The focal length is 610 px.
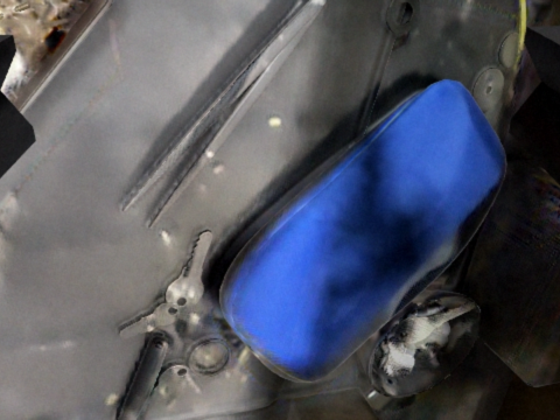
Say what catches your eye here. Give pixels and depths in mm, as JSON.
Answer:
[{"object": "blue glasses case", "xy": [329, 302], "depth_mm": 298}, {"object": "tweezers", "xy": [270, 64], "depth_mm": 263}]

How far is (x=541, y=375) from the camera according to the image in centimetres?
33.2

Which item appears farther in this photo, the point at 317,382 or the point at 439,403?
the point at 439,403

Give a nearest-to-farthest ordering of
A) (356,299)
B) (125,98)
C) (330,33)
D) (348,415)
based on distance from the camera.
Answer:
(125,98) < (330,33) < (356,299) < (348,415)

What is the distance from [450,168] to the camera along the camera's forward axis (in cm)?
29.2

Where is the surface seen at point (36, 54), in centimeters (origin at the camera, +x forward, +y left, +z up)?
(22.1, 8.8, 5.6)

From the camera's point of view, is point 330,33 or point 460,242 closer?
point 330,33

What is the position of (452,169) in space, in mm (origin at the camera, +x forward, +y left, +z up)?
(293, -83, 19)

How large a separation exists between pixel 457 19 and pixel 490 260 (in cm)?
14.2

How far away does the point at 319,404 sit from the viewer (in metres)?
0.377

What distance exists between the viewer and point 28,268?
0.270 m

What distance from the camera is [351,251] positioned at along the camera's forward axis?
0.289 meters

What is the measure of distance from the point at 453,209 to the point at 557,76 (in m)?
0.207

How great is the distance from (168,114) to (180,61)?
0.92 inches

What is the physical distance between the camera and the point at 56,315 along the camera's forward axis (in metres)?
0.286

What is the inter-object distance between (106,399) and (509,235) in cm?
23.7

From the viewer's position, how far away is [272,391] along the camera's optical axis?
360mm

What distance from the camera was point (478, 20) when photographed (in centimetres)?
30.3
